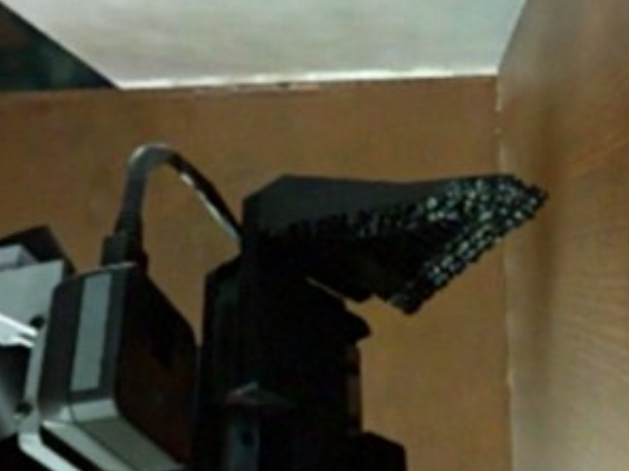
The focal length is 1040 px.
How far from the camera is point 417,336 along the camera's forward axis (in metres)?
0.960

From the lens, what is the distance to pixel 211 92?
1004 mm

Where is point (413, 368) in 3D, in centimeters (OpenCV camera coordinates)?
(9.1, 12.3, 95.8)

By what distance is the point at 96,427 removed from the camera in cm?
24.2

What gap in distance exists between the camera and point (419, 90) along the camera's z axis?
98.2 cm

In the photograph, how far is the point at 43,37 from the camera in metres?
1.057

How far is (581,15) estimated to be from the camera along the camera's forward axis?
0.524 meters

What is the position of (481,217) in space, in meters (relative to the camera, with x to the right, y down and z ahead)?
(0.049, -0.005, 0.307)

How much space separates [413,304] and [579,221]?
223 millimetres

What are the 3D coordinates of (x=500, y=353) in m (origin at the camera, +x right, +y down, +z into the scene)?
(0.172, 0.109, 0.950)

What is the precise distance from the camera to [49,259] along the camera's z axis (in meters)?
0.363

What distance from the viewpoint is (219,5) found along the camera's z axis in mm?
761

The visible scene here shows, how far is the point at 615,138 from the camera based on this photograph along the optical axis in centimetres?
44.6
